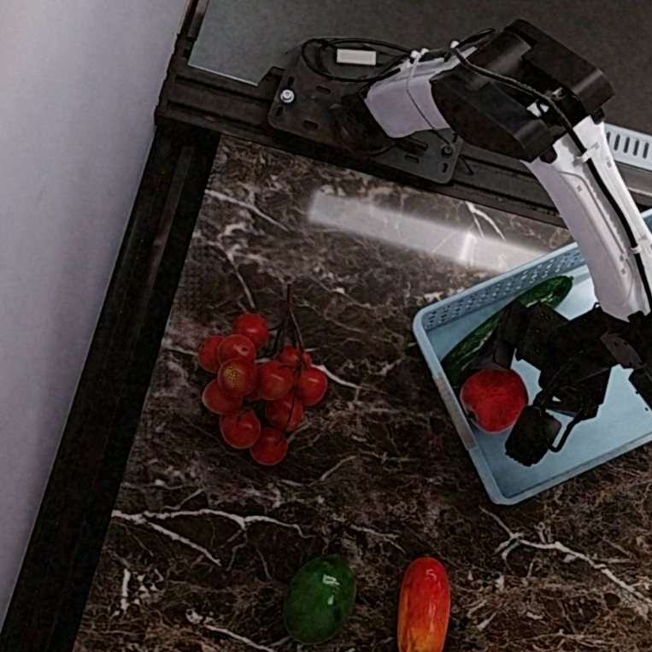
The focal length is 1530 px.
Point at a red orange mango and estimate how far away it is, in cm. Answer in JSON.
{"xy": [433, 599], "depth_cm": 147.3}
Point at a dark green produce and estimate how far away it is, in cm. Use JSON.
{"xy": [308, 600], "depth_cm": 144.3}
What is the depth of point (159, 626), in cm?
148.1
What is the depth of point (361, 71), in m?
1.615
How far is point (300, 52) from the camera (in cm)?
163.1
